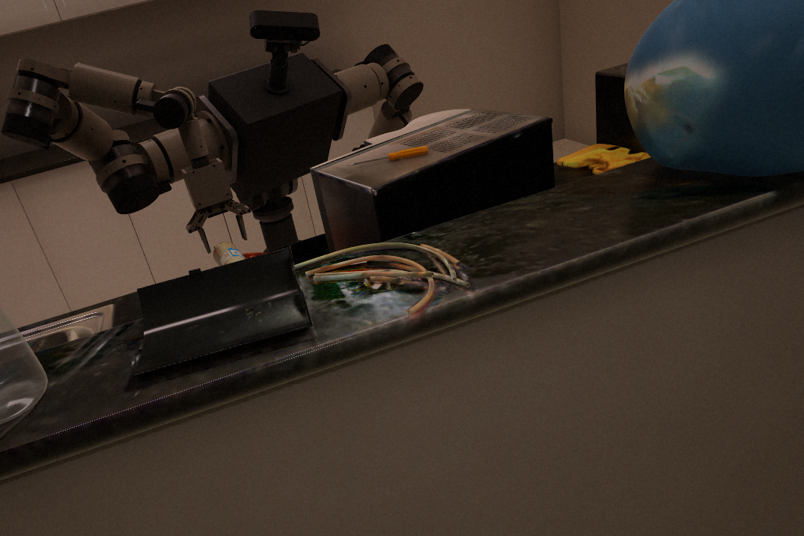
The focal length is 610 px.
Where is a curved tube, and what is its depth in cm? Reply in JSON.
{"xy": [415, 275], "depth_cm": 75.4}
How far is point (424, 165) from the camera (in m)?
0.960
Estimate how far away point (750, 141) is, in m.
0.752
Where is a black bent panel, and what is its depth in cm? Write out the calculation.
Location: (183, 308)
Edges: (143, 328), (300, 284)
Apparent size = √((300 − 143)² + (328 − 284)²) = 163 px
Physical size ≈ 21.2 cm
Depth = focal length × physical size ÷ apparent size = 610 × 21.2 ÷ 163 = 79.3 cm
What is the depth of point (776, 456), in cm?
101.8
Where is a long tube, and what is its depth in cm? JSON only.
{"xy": [389, 257], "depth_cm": 80.2}
